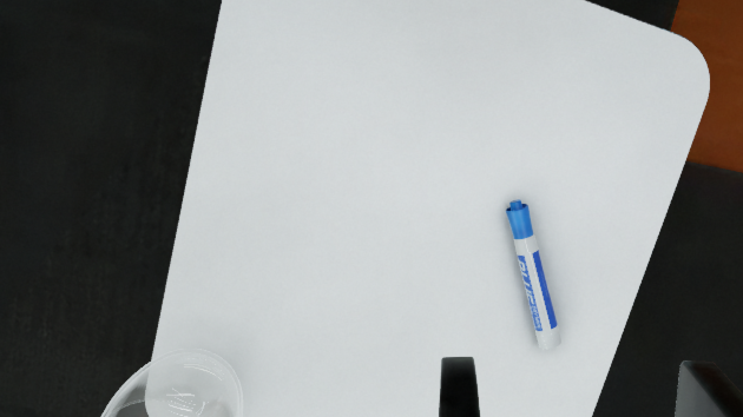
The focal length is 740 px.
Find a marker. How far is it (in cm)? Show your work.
Pixel: (543, 310)
Edge pixels: (524, 239), (551, 348)
Span in the image = √((551 - 524)² + (348 - 239)²) = 112 px
Physical span ≈ 9.2 cm
Depth = focal length × physical span / span in the image = 740 × 9.2 / 112 = 60.8 cm
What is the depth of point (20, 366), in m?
1.206
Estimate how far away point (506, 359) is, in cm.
60.3
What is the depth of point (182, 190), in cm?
115.2
